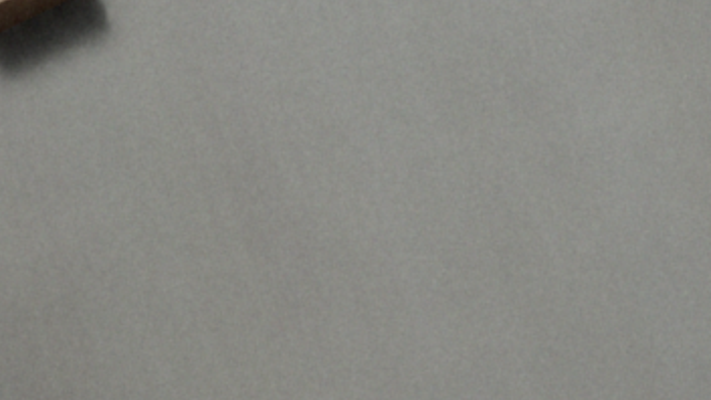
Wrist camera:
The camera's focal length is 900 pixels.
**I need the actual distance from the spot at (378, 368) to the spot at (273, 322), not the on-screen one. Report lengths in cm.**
1.6cm.

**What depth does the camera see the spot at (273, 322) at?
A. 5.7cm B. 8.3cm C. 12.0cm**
C

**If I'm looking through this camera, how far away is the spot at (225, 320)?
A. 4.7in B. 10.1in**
A

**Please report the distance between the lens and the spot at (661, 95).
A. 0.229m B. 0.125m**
B

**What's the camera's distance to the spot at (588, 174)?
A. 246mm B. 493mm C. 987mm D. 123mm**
D

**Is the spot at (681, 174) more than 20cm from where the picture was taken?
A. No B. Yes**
A

